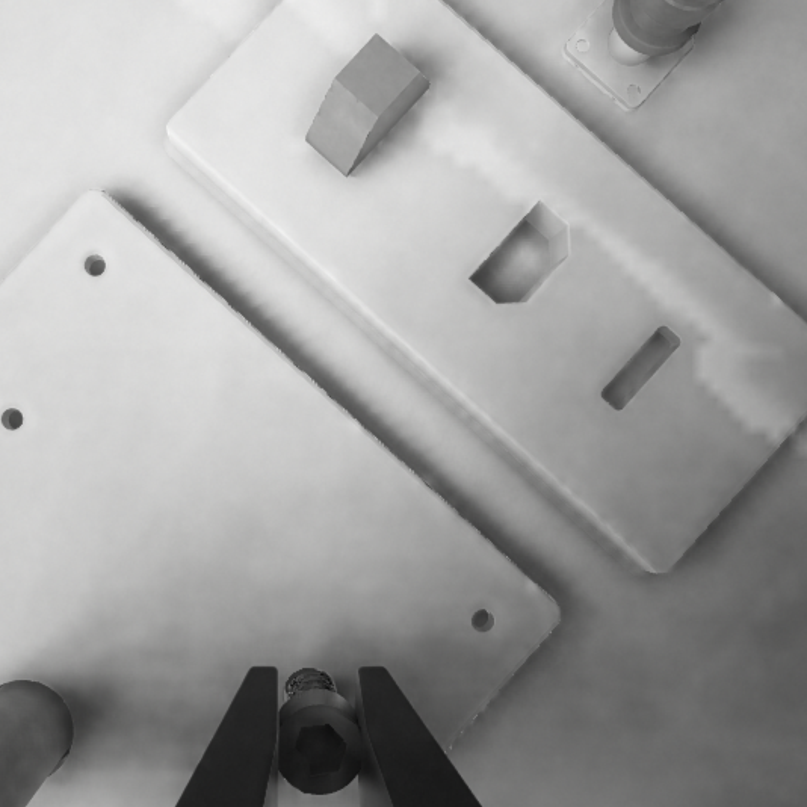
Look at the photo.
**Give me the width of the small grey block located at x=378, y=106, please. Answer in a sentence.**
A grasp on the small grey block located at x=378, y=106 requires a jaw opening of about 21 millimetres.

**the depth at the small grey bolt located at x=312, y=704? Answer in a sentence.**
Relative to the camera, the small grey bolt located at x=312, y=704 sits at a depth of 125 millimetres.

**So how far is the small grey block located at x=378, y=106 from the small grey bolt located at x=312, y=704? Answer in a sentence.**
In the real scene, the small grey block located at x=378, y=106 and the small grey bolt located at x=312, y=704 are separated by 90 millimetres, point to point.

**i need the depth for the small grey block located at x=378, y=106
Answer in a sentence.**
The distance between the lens and the small grey block located at x=378, y=106 is 140 millimetres.

